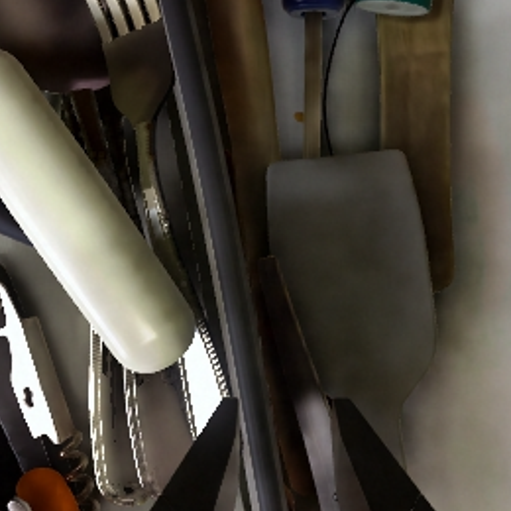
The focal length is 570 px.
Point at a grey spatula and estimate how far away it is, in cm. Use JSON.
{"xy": [374, 264], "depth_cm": 19.5}
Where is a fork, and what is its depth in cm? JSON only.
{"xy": [201, 378], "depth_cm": 19.6}
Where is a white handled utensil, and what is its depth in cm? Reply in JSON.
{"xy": [22, 177], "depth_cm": 16.7}
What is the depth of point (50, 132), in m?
0.167
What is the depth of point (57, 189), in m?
0.166
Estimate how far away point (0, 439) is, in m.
0.216
